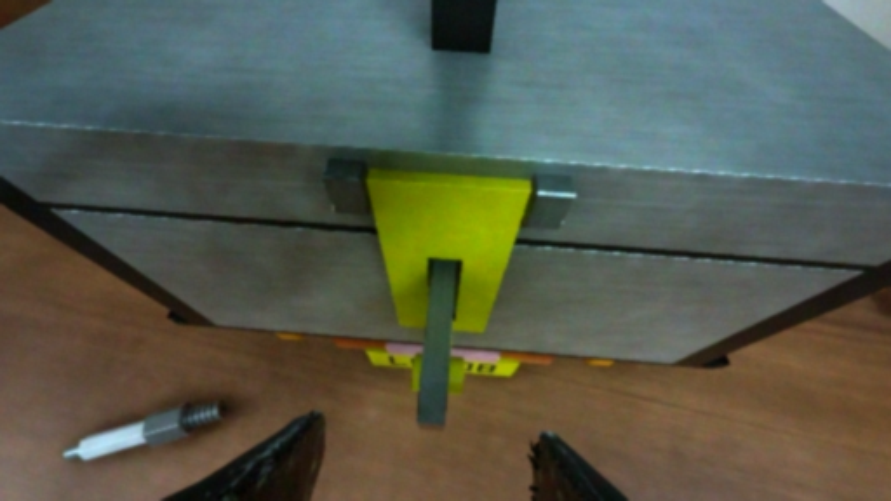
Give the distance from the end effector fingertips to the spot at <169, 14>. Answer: 131 millimetres.
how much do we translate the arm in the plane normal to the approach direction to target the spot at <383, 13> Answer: Left: 14 millimetres and up: 112 millimetres.
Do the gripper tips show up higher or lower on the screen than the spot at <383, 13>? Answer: Lower.
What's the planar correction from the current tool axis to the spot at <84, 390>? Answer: Left: 214 millimetres and down: 57 millimetres.
